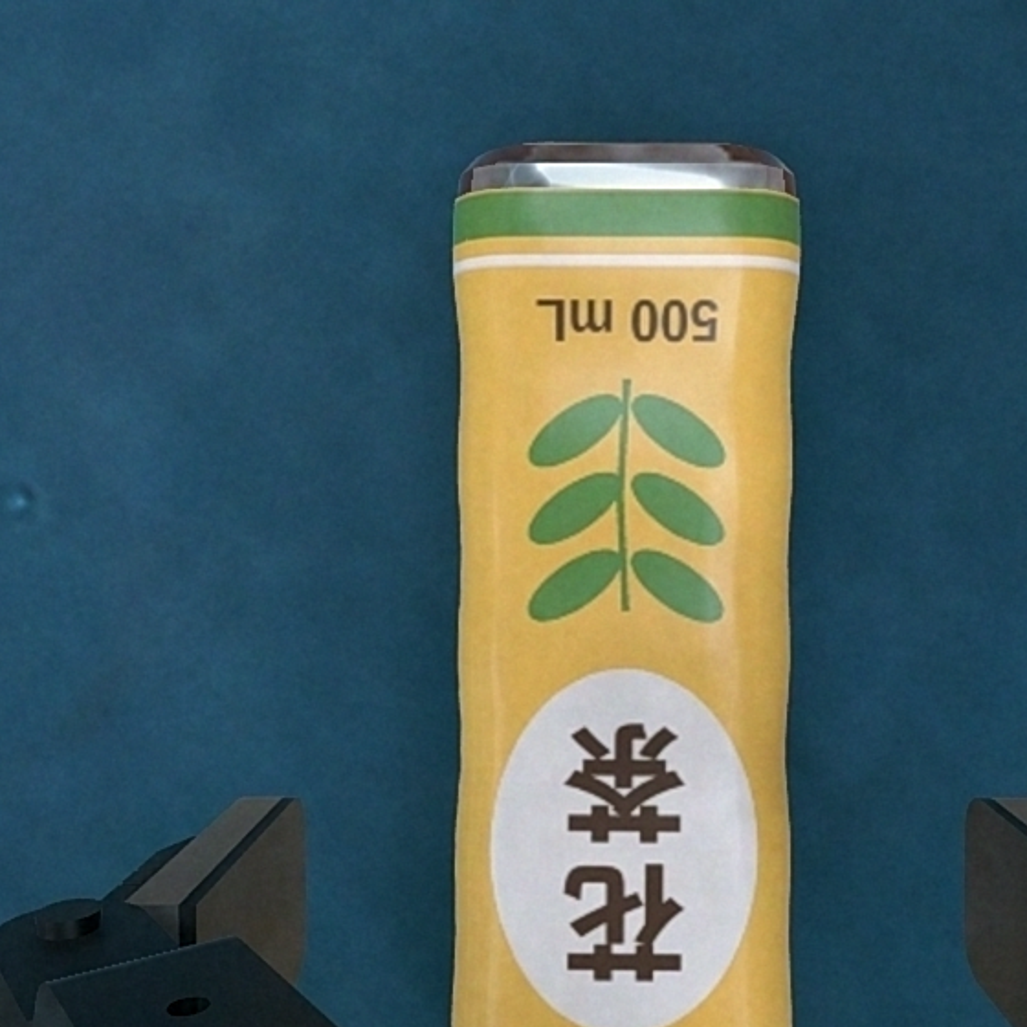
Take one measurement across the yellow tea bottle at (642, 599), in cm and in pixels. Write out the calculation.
Real size ≈ 5.2 cm
Opposite edges: (460, 599), (788, 600)
Size in pixels = √((788 − 460)² + (600 − 599)²) = 328 px
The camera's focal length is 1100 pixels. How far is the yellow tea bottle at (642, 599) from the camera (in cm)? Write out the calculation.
Depth = focal length × real size ÷ size in pixels = 1100 × 5.2 ÷ 328 = 17.4 cm
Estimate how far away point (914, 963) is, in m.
0.233
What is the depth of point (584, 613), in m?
0.172
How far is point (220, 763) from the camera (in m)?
0.231
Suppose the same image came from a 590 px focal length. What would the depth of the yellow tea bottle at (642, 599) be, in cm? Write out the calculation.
Depth = focal length × real size ÷ size in pixels = 590 × 5.2 ÷ 328 = 9.4 cm
